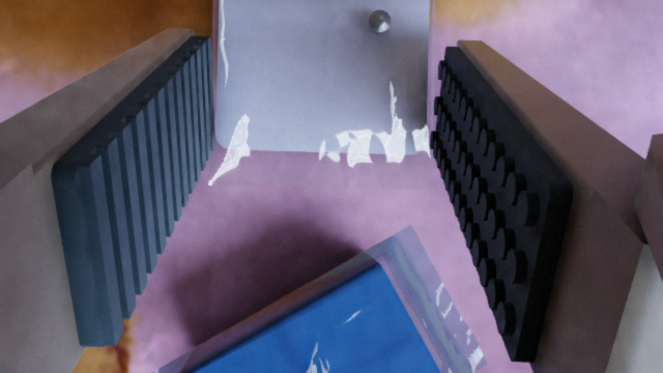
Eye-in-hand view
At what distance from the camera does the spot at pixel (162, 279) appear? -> 4.8 in.
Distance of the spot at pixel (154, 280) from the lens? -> 4.8 in.
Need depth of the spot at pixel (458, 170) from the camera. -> 3.4 in.
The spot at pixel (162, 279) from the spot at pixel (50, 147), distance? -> 2.9 in.
